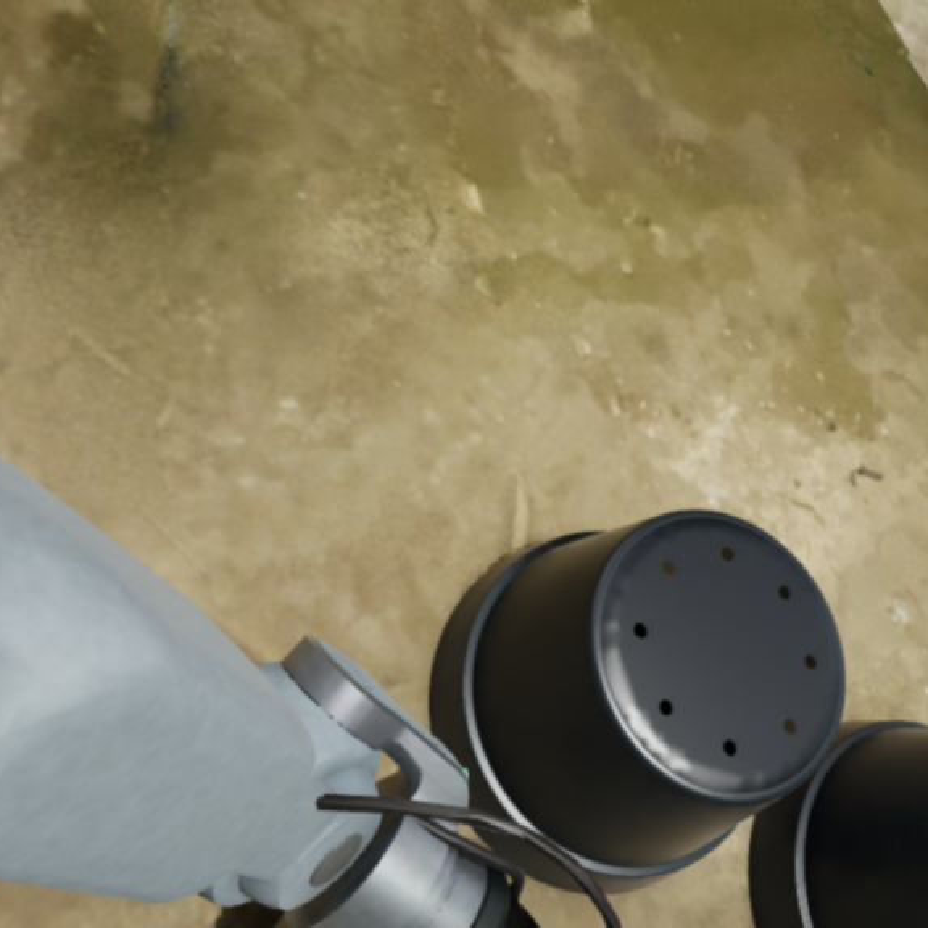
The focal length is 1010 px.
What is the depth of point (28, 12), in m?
0.653
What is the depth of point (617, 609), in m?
0.497
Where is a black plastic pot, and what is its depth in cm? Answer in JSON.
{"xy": [571, 662], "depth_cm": 49.7}
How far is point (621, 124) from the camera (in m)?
0.869
